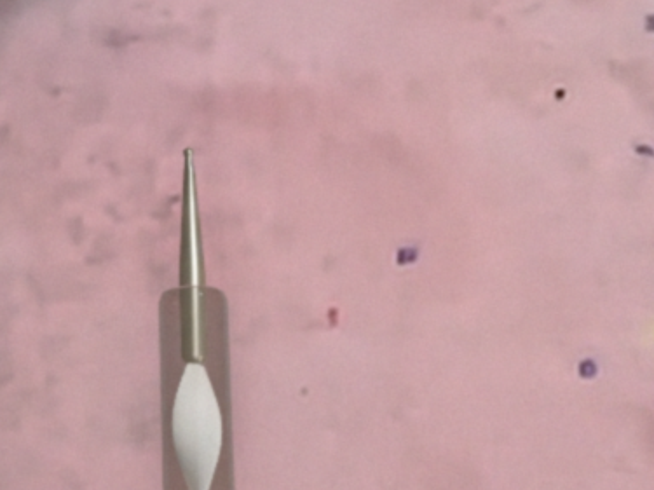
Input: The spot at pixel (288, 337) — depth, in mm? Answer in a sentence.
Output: The spot at pixel (288, 337) lies at roughly 141 mm from the camera.
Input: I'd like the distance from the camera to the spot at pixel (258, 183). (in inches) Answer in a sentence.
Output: The camera sees the spot at pixel (258, 183) at a depth of 5.7 in.
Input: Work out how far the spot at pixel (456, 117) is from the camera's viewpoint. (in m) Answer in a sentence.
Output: The distance from the camera to the spot at pixel (456, 117) is 0.150 m.
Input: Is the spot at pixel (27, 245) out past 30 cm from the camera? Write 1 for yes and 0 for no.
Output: 0
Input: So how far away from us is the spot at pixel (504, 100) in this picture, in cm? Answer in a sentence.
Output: The depth of the spot at pixel (504, 100) is 15.2 cm.
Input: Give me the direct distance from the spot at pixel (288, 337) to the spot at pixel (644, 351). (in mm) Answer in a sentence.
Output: Taking depth into account, the spot at pixel (288, 337) and the spot at pixel (644, 351) are 48 mm apart.
